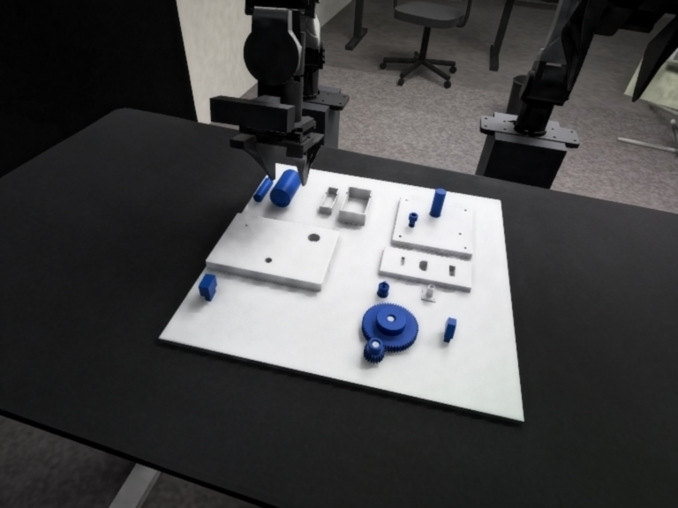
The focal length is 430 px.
[request] Estimate depth: the thick blue cylinder located at (x=278, y=197). Report lengths in millimetres. Just the number.
[reply] 633
[request] what's the gap in depth from the spot at (x=438, y=279) to the spot at (x=316, y=167)
Report lengths in millimetres. Just the number.
[reply] 211
[request] Give the depth of the spot at (x=322, y=399) relative to the camera. Report lengths in millimetres. Just the number.
[reply] 423
[request] What's the z-distance of the spot at (x=555, y=249) from the camera (millimetres)? Just the number.
[reply] 615
[request] Who's farther from the camera here, the spot at (x=355, y=409) or the spot at (x=182, y=502)?
[reply] spot at (x=182, y=502)
[request] How far off is the spot at (x=182, y=502) from the thick blue cylinder located at (x=278, y=197) (millimetres)? Just the number.
[reply] 926
